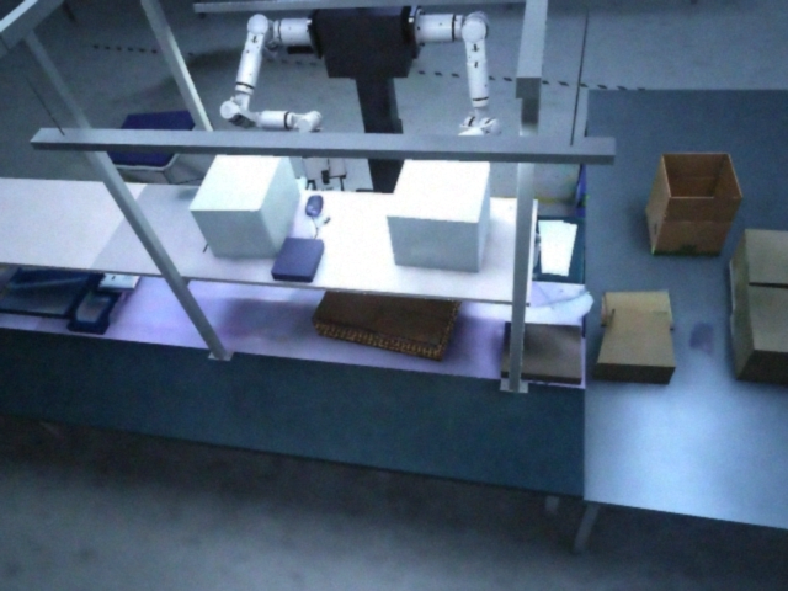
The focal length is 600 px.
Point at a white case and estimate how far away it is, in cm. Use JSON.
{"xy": [260, 188], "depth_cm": 175.1}
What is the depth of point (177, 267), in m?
1.873
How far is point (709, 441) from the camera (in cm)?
175.8
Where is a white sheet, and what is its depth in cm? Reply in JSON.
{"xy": [555, 241], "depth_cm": 229.9}
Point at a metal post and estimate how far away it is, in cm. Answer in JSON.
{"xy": [168, 49], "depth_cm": 173.1}
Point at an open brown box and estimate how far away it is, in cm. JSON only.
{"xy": [687, 213], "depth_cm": 205.5}
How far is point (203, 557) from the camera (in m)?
2.320
